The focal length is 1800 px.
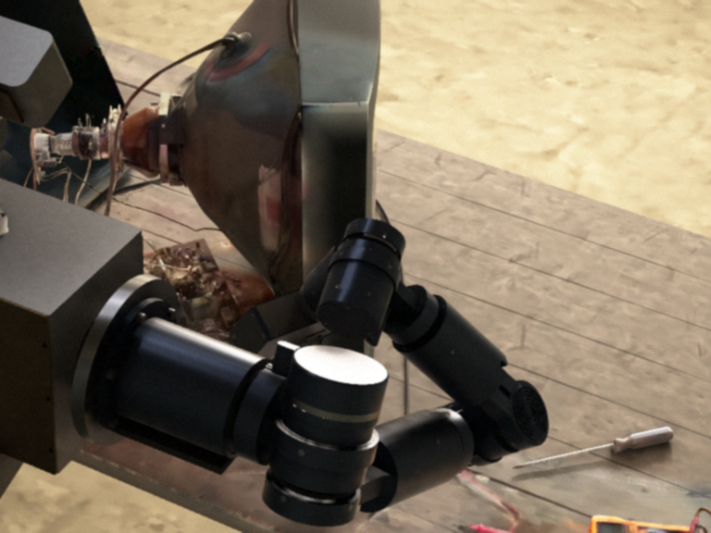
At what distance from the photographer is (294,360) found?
66.11 inches

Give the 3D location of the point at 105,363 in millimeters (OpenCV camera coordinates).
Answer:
(-239, 92, 1720)

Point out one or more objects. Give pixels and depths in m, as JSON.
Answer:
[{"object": "long screwdriver", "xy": [642, 440], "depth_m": 2.272}]

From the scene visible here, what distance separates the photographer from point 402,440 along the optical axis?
181.0 centimetres

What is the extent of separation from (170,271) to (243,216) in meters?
0.314

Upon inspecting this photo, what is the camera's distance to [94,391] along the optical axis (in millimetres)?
1729

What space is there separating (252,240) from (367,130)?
0.885 feet

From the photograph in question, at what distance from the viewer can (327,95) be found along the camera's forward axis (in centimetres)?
201.3

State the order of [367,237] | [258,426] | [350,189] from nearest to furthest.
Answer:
[258,426] < [367,237] < [350,189]

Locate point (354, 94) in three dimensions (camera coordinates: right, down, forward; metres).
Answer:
(-0.002, -0.192, 2.017)

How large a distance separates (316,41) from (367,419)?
0.597 m

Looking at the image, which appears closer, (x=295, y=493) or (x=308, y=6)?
(x=295, y=493)

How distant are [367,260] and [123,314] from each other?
0.802 ft

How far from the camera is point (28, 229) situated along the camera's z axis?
5.865 ft

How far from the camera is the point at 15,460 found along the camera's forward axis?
6.184 ft

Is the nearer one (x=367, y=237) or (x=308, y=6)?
(x=367, y=237)

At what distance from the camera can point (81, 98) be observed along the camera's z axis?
274.8 cm

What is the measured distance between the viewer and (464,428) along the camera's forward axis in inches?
74.77
